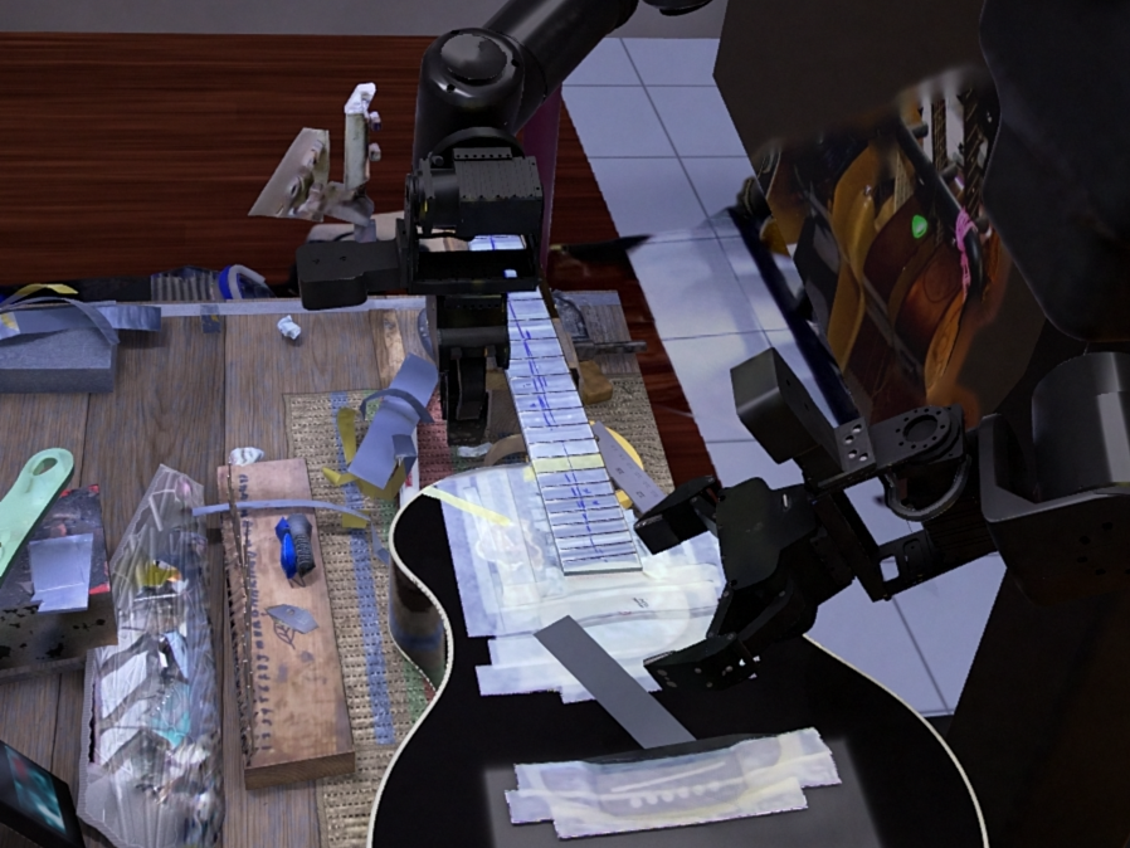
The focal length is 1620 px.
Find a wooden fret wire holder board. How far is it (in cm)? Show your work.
Position in the image: (302, 714)
Edge pixels: (230, 626), (333, 617)
Span in pixels = sqrt((333 - 230)^2 + (626 - 617)^2) = 103 px
Real span: about 7.3 cm
Distance from the camera = focal length * real span / span in pixels = 1620 * 7.3 / 103 = 114.8 cm
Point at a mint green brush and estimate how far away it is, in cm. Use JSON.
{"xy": [28, 512], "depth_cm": 114.9}
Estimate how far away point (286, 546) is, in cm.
119.9
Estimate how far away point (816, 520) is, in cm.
93.2
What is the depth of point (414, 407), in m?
1.333
